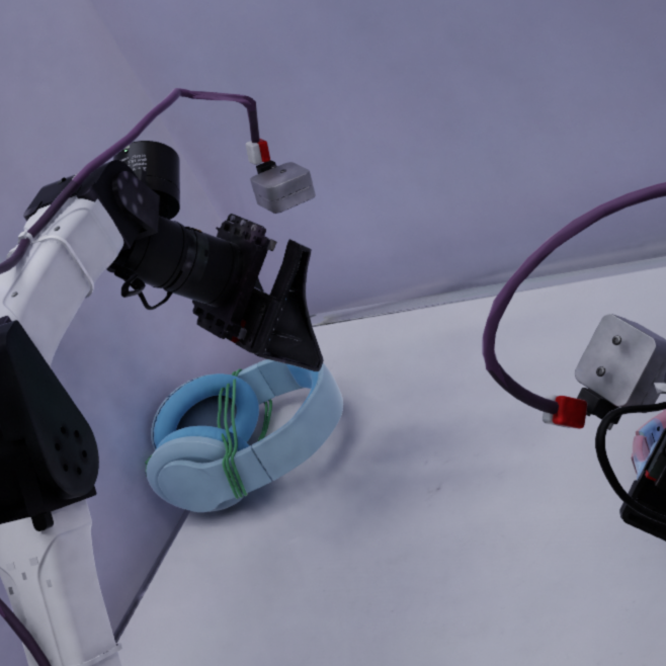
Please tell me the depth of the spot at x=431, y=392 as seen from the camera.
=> about 1.51 m
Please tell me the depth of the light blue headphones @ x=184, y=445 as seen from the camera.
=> about 1.48 m
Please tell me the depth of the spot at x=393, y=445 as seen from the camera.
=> about 1.47 m
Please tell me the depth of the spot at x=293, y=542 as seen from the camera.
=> about 1.43 m
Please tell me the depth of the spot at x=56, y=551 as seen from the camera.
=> about 1.02 m
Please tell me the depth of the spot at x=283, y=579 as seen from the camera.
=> about 1.39 m
